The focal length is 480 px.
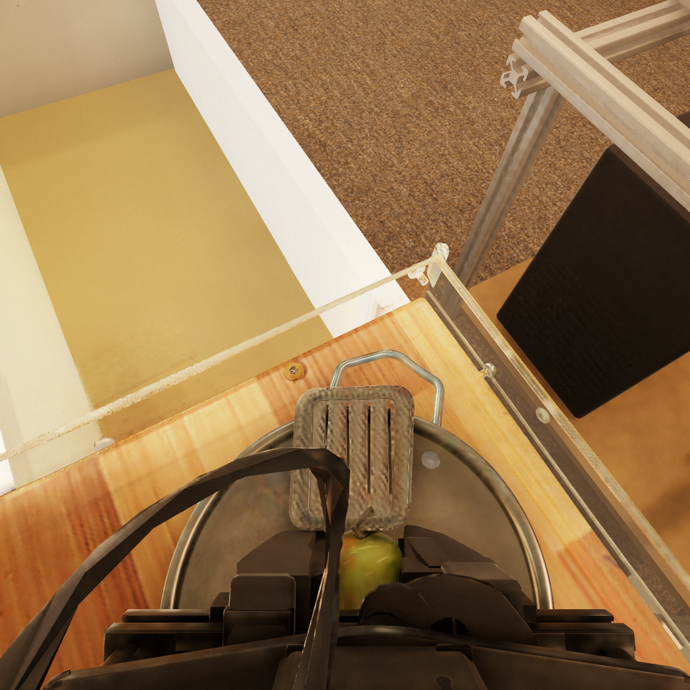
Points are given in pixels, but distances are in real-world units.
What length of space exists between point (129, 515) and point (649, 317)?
1.368 feet

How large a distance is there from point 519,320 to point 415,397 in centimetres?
43.0

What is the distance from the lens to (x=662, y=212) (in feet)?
1.156

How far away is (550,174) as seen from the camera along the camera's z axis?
967mm

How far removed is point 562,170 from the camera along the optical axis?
3.191 feet

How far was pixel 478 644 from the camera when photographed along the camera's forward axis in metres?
0.071

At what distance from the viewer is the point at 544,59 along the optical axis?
0.960 ft

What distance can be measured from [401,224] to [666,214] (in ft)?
1.880

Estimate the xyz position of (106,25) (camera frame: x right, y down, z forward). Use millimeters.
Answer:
(-173, -231, 344)

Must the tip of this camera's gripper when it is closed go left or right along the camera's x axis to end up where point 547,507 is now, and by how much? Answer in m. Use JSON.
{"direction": "right", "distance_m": 0.064}

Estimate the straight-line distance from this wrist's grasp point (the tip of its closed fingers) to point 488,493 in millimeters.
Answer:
41

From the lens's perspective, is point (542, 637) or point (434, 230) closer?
point (542, 637)

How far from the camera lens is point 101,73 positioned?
0.368 metres

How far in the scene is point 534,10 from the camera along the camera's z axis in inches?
48.13

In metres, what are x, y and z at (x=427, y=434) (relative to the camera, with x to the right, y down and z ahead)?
(0.024, 0.026, 0.138)

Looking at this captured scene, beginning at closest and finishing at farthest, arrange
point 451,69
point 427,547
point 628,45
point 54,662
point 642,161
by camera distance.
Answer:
1. point 427,547
2. point 54,662
3. point 642,161
4. point 628,45
5. point 451,69

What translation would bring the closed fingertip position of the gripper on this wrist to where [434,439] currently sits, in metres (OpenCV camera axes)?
(0.021, -0.036, 0.005)

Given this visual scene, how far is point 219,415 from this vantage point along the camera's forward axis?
0.563ft

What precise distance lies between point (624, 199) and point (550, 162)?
691 millimetres

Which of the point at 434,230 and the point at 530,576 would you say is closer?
the point at 530,576

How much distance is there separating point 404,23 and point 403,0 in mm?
98

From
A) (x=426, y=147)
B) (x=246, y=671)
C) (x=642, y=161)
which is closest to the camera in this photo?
(x=246, y=671)

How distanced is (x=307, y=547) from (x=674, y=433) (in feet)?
1.949

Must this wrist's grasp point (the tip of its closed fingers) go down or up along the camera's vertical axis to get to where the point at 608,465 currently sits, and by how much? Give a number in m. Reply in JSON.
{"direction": "down", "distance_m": 0.072}

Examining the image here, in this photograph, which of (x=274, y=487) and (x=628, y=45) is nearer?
(x=274, y=487)

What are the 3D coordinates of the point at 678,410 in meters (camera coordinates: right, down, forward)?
(0.396, 0.078, 0.565)

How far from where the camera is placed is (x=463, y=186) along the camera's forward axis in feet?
3.090
